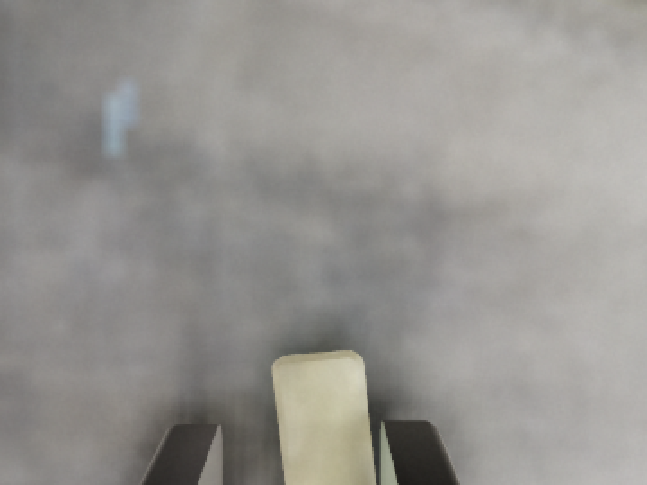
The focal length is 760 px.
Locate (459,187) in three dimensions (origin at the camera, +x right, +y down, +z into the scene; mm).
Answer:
(17, -7, 92)

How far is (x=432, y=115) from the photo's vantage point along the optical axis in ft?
0.292

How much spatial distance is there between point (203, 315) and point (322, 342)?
0.015 meters

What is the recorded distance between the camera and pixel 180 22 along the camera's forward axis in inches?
3.22

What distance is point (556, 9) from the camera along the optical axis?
3.41 inches

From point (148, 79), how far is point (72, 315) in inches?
1.12

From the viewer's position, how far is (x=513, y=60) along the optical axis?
0.089 metres

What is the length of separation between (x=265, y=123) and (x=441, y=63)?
2.2cm

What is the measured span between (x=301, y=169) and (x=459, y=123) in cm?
2.0

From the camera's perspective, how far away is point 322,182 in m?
0.089

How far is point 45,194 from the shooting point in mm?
84

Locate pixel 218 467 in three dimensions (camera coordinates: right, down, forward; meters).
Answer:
(-0.012, 0.026, 0.088)

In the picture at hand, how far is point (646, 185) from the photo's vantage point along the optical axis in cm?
9.6

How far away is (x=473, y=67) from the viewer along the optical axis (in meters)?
0.088

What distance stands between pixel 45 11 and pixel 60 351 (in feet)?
0.126

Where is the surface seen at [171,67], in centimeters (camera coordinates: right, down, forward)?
(-1.7, -1.9, 8.3)

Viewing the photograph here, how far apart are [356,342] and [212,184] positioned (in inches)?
1.05

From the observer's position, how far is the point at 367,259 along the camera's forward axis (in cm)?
9.2
